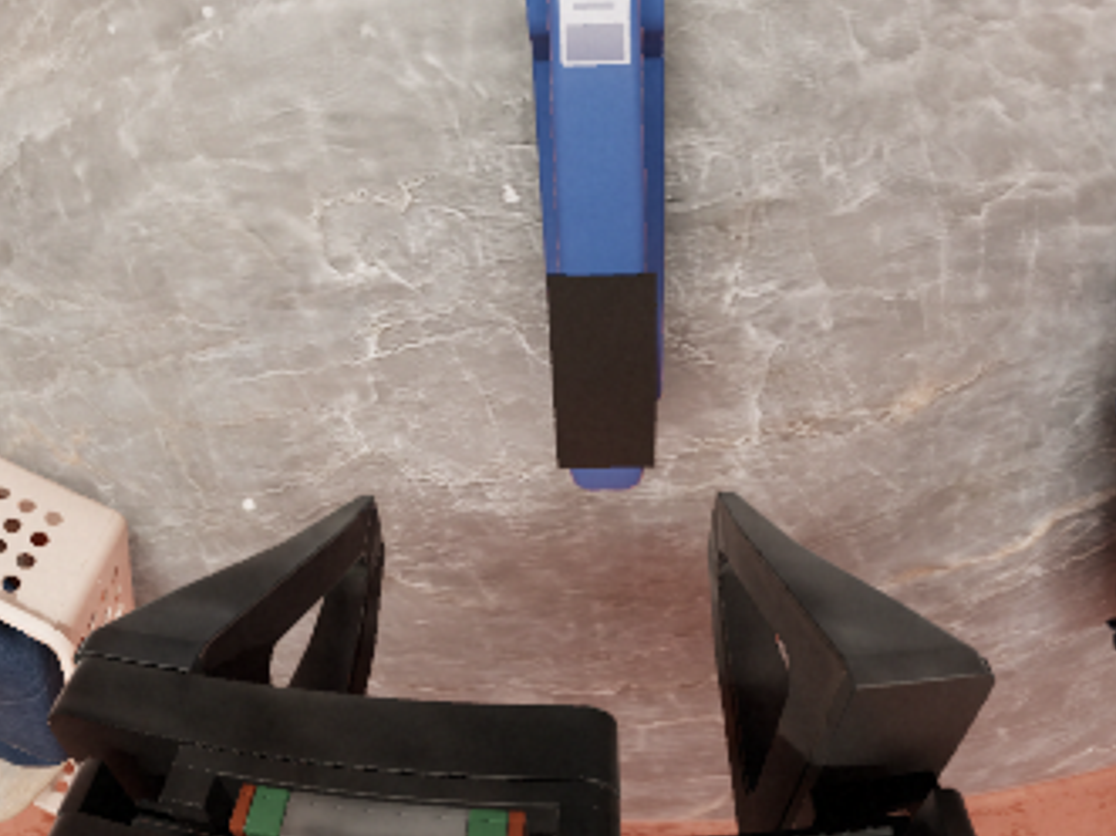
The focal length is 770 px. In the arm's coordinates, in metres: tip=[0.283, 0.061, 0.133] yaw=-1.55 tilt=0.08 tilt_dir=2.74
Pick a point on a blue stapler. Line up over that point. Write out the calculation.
Blue stapler: pixel (611, 429)
Spot straight below the gripper: (556, 387)
Gap right in the image ≈ 0.015 m
Gap up in the image ≈ -0.012 m
Image right, in the arm's axes = (cos(yaw), sin(yaw)) = (cos(-1.55), sin(-1.55)) = (0.021, -1.000)
Image up, in the arm's axes = (-sin(yaw), cos(yaw)) = (1.000, 0.021)
Move = gap right × image right + gap up × image up = 0.015 × (0.021, -1.000) + (-0.012) × (1.000, 0.021) = (-0.012, -0.015) m
Goal = tip + move = (0.283, 0.061) + (-0.012, -0.015) = (0.271, 0.046) m
Length of the move = √((-0.012)² + (-0.015)²) = 0.019 m
Already lined up (within 0.02 m)? 0.019 < 0.02, so yes
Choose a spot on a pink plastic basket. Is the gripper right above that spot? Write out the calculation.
Pink plastic basket: pixel (82, 547)
Spot straight below the gripper: (556, 387)
Gap right in the image ≈ -0.217 m
Gap up in the image ≈ -0.112 m
Image right, in the arm's axes = (cos(yaw), sin(yaw)) = (cos(-1.55), sin(-1.55)) = (0.021, -1.000)
Image up, in the arm's axes = (-sin(yaw), cos(yaw)) = (1.000, 0.021)
Move = gap right × image right + gap up × image up = -0.217 × (0.021, -1.000) + (-0.112) × (1.000, 0.021) = (-0.117, 0.215) m
Goal = tip + move = (0.283, 0.061) + (-0.117, 0.215) = (0.166, 0.276) m
Length of the move = √((-0.117)² + 0.215²) = 0.245 m
Lined up (within 0.02 m)? 0.245 ≥ 0.02, so no
